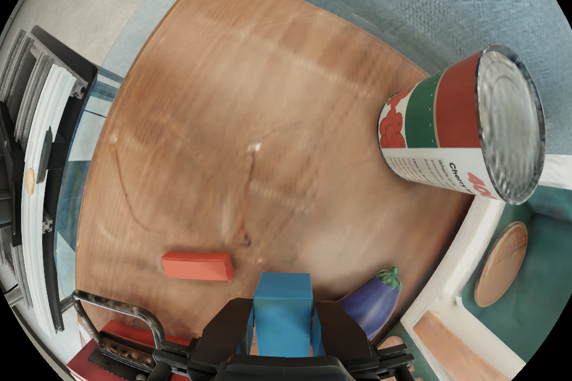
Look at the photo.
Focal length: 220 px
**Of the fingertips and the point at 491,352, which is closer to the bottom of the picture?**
the point at 491,352

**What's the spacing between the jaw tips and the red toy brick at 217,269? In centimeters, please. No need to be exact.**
5 centimetres

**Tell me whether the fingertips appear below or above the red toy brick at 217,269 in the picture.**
below

